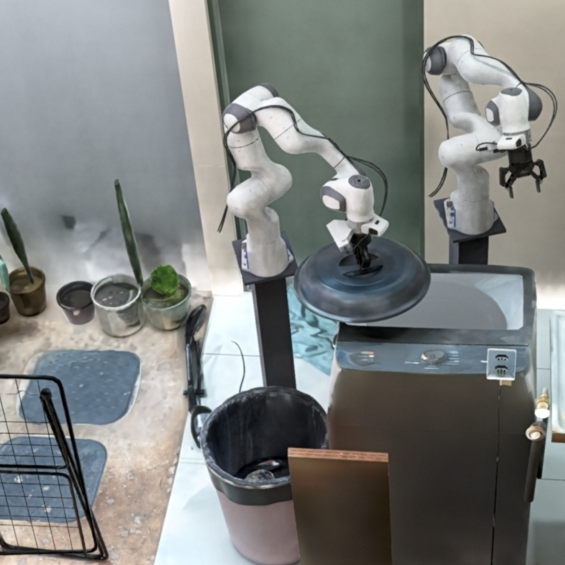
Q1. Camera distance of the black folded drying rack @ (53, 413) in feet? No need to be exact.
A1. 14 feet

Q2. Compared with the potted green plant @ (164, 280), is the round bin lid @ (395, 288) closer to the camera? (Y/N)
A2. Y

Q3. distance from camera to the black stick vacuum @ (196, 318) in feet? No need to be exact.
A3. 20 feet

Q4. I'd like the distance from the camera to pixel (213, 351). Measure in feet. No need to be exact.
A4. 19 feet

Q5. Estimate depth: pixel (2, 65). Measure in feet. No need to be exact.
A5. 18 feet

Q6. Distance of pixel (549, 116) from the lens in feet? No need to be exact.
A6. 17 feet

